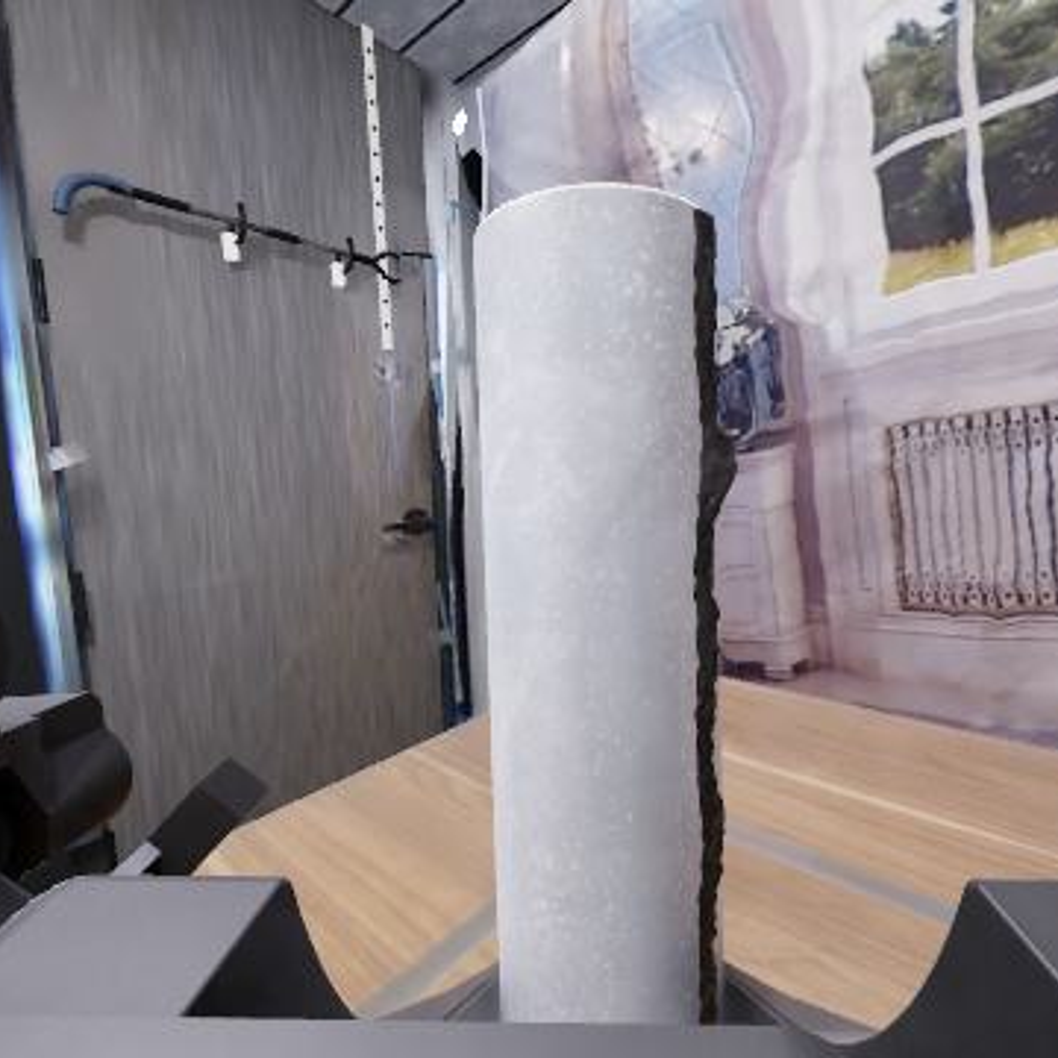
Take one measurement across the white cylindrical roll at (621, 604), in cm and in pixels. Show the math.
True span ≈ 4.1 cm
Opposite edges: (488, 610), (719, 601)
Apparent span = √((719 − 488)² + (610 − 601)²) = 231 px
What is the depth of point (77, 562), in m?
1.22
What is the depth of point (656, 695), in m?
0.09
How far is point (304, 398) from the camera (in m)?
1.57
